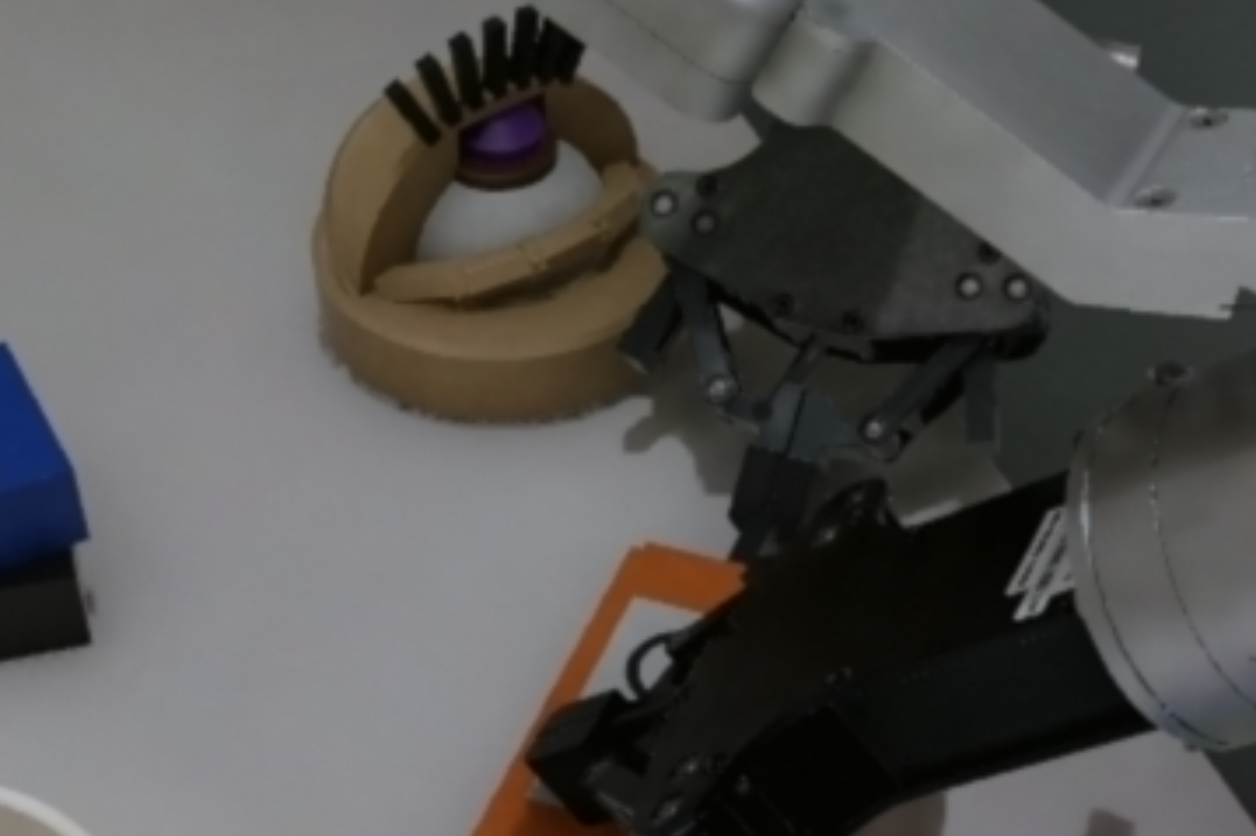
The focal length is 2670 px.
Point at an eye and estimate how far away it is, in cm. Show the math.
Pixel: (488, 320)
Opposite edges: (473, 45), (500, 419)
Size in the image = sqrt((500 - 473)^2 + (419 - 45)^2) = 375 px
Actual size: about 8.3 cm
Depth = focal length * actual size / size in the image = 2670 * 8.3 / 375 = 59.1 cm
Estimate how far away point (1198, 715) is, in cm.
39.5
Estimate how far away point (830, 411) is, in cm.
57.6
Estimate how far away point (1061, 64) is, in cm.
37.1
